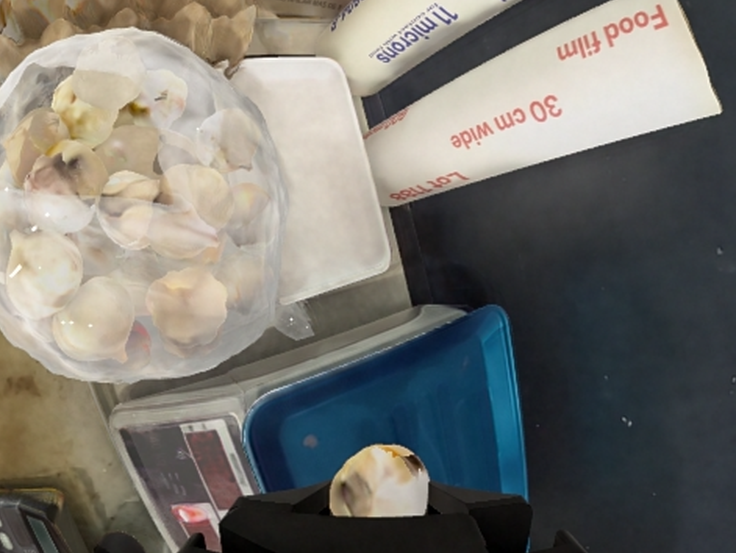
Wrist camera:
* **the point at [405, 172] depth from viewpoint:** 0.31 metres.
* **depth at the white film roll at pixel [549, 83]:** 0.18 metres.
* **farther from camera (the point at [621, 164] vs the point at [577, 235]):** The point at [577, 235].
